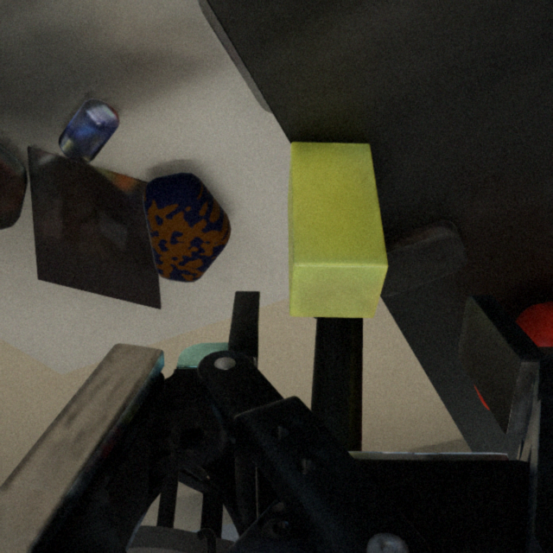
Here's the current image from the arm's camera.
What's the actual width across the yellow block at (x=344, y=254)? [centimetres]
The yellow block at (x=344, y=254) has a width of 3.1 cm.
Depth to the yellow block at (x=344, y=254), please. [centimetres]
Along the camera's viewing axis, the yellow block at (x=344, y=254) is 18.2 cm out.
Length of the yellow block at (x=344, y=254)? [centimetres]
The object referred to as the yellow block at (x=344, y=254) is roughly 6.5 cm long.
